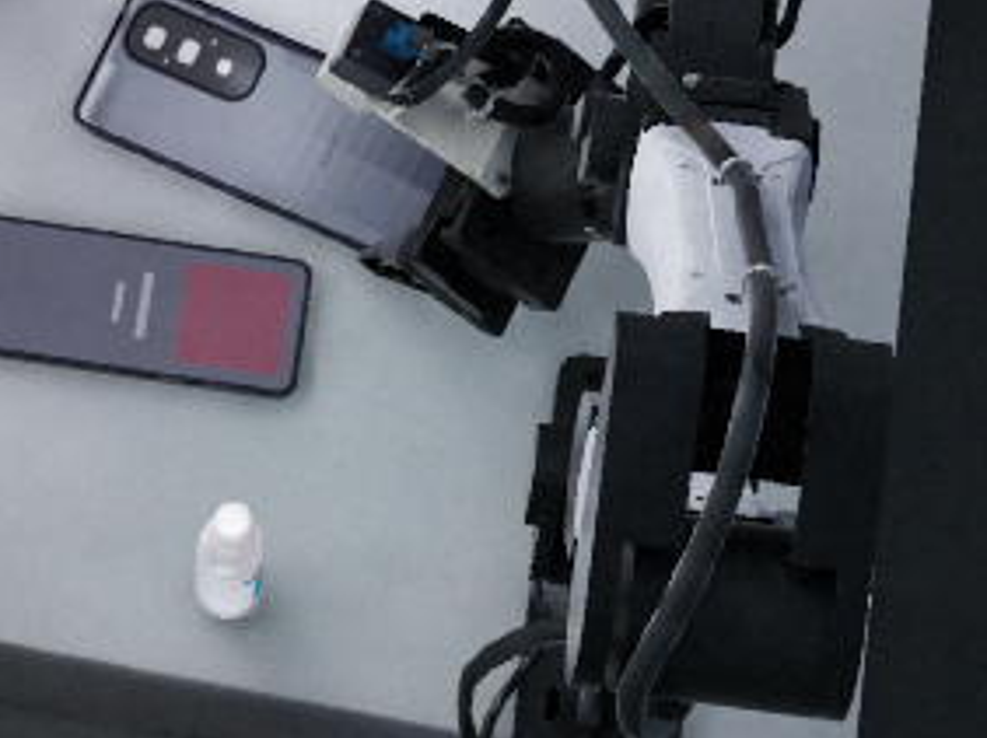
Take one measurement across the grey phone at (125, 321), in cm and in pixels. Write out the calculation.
Physical span ~ 6.5 cm
Endpoints: (117, 377), (138, 234)
Span in pixels = sqrt((138 - 117)**2 + (377 - 234)**2) = 145 px
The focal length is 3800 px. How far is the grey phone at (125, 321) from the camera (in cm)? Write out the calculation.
Depth = focal length * physical span / span in pixels = 3800 * 6.5 / 145 = 170.3 cm
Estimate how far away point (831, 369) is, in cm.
123.0
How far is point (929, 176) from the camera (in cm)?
257.2
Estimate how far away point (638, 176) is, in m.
1.41
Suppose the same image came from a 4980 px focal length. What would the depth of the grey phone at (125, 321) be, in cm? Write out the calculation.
Depth = focal length * physical span / span in pixels = 4980 * 6.5 / 145 = 223.2 cm
